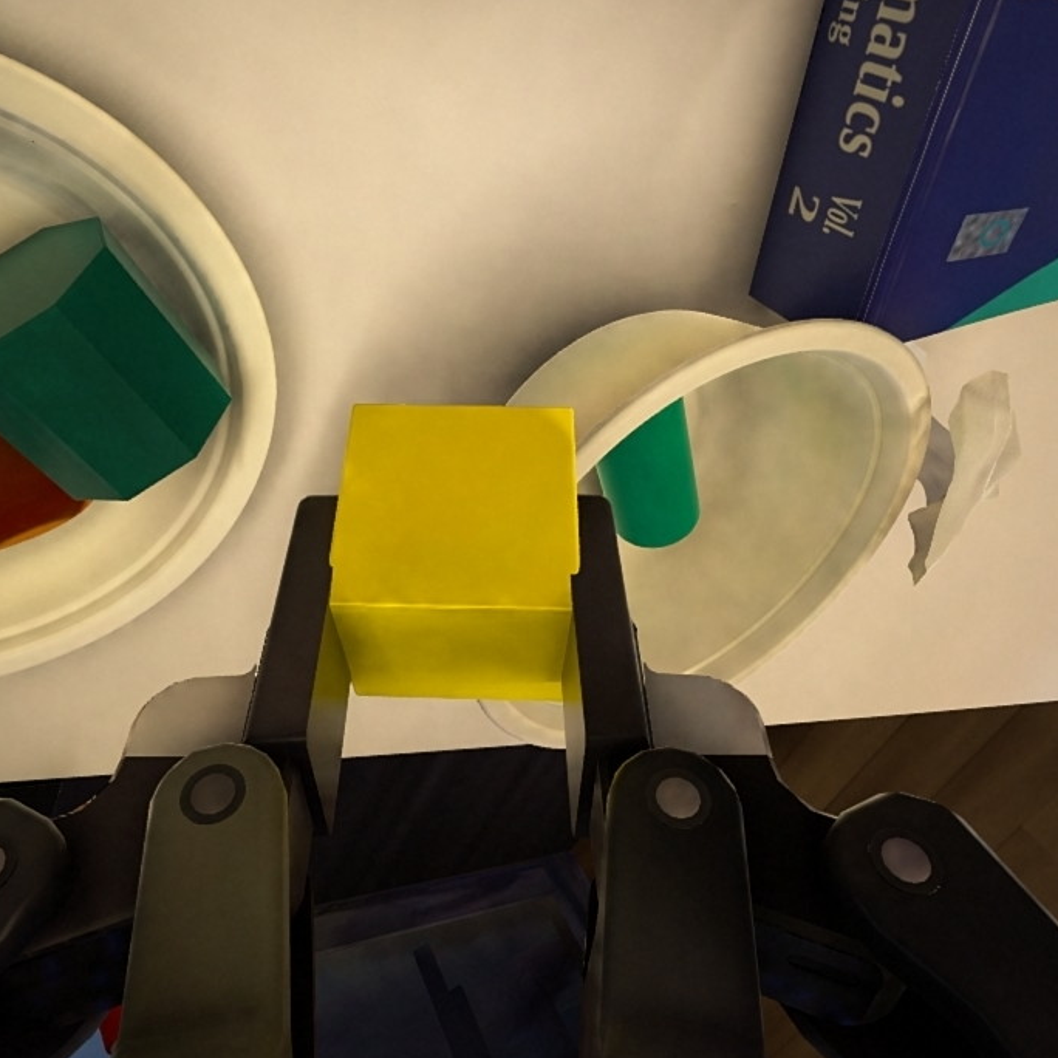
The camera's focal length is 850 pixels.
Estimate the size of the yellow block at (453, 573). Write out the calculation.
Physical span ≈ 4.1 cm
Opposite edges: (451, 698), (458, 405)
Span in pixels = √((458 − 451)² + (698 − 405)²) = 293 px
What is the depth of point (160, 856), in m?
0.072
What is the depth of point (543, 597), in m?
0.098
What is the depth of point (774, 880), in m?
0.075
